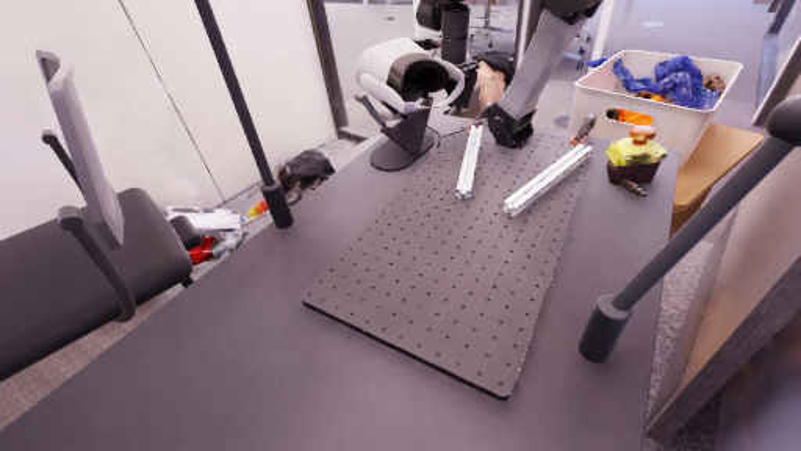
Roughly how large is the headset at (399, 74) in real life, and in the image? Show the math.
True size ≈ 18.4 cm
Opposite edges: (363, 53), (448, 104)
Apparent size = sqrt((448 - 363)^2 + (104 - 53)^2) = 99 px
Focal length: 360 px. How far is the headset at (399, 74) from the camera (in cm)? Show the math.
Depth = focal length * true size / apparent size = 360 * 18.4 / 99 = 66.9 cm
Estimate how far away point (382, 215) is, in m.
0.638
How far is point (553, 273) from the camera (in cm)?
52.0
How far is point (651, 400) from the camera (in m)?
1.104
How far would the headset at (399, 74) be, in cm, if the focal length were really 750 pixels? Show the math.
Depth = focal length * true size / apparent size = 750 * 18.4 / 99 = 139.4 cm
